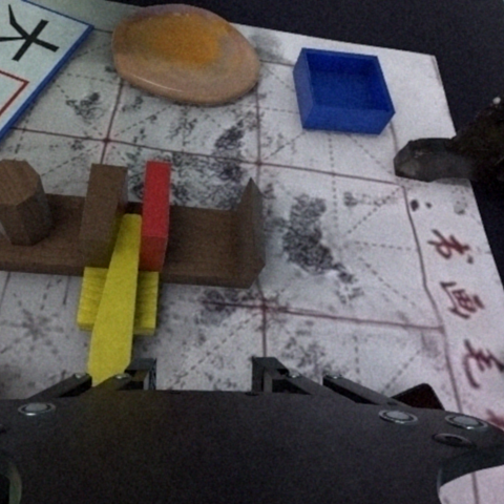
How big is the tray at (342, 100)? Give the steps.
Actual size ≈ 6.5 cm
Edge pixels: (295, 87), (390, 95)
Apparent size = √((390 − 295)² + (95 − 87)²) = 95 px
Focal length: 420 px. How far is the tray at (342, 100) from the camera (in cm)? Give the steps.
Depth = focal length × actual size / apparent size = 420 × 6.5 / 95 = 28.7 cm
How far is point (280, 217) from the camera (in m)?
0.262
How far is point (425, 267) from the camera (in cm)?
26.1
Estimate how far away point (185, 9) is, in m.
0.325
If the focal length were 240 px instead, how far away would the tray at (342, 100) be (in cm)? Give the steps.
Depth = focal length × actual size / apparent size = 240 × 6.5 / 95 = 16.4 cm
